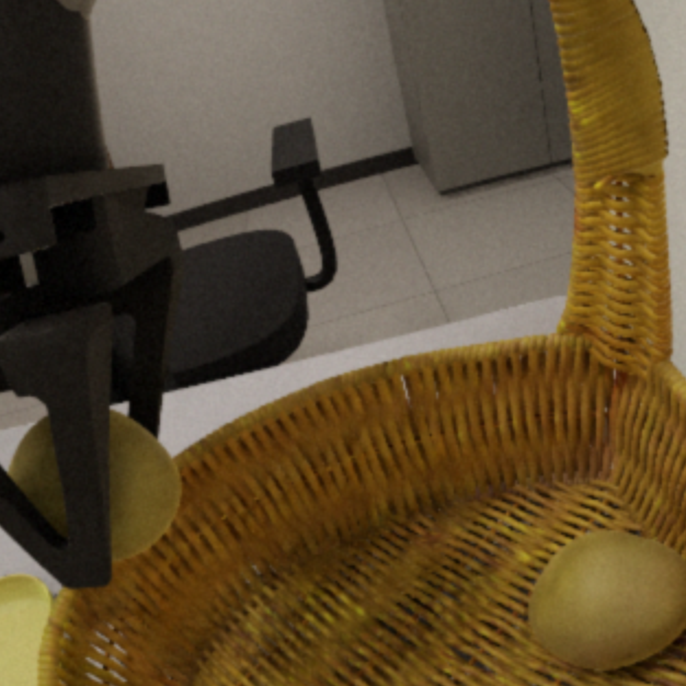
[INFO] distance between the yellow wicker handbasket at (294, 489) and the surface at (156, 428): 3.7 inches
[INFO] lens-to-yellow wicker handbasket at (294, 489) distance: 11.5 inches
[INFO] the surface at (229, 281) depth (from camera): 46.6 inches
[INFO] nearest pick (the surface at (570, 310), the surface at (610, 630)): the surface at (610, 630)
[INFO] range delta the surface at (641, 454) minus the surface at (156, 428): 1.5 inches
